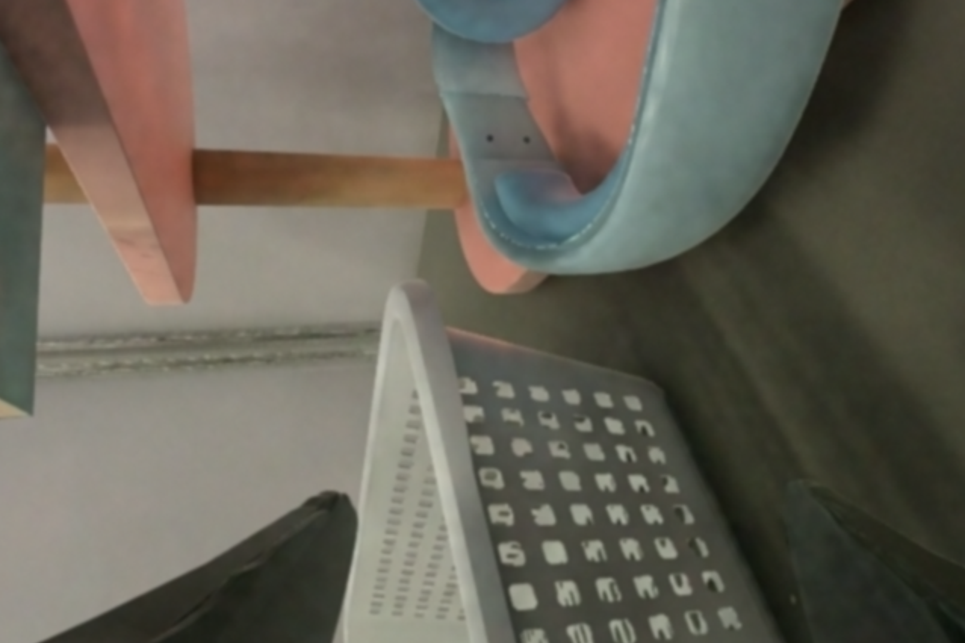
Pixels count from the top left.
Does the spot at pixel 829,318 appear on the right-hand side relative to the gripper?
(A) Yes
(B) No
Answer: (A)
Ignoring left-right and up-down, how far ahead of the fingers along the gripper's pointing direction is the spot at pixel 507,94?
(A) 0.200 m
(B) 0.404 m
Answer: (A)
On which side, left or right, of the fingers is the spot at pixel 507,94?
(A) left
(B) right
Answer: (A)
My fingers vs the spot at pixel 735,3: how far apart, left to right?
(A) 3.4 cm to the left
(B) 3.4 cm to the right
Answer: (B)
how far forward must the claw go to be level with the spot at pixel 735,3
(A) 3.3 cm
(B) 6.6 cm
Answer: (B)
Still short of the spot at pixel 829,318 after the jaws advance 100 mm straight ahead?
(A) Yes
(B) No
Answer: (B)
